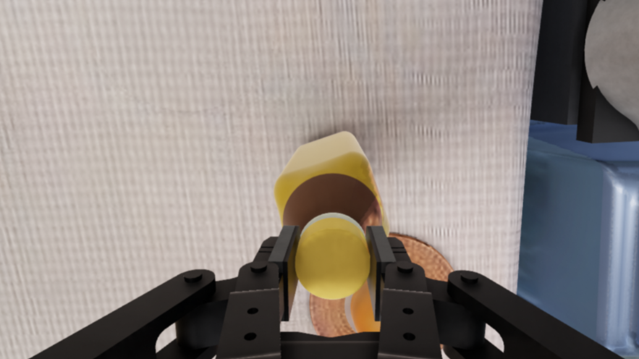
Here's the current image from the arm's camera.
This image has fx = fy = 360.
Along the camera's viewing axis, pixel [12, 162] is 38 cm out.
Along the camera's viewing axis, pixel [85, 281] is 40 cm out.
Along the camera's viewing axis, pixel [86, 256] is 40 cm out.
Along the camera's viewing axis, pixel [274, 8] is 33 cm out.
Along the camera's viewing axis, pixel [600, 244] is 43 cm out.
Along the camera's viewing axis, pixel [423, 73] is 33 cm out.
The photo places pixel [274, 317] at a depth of 8 cm.
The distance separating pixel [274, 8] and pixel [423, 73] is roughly 15 cm.
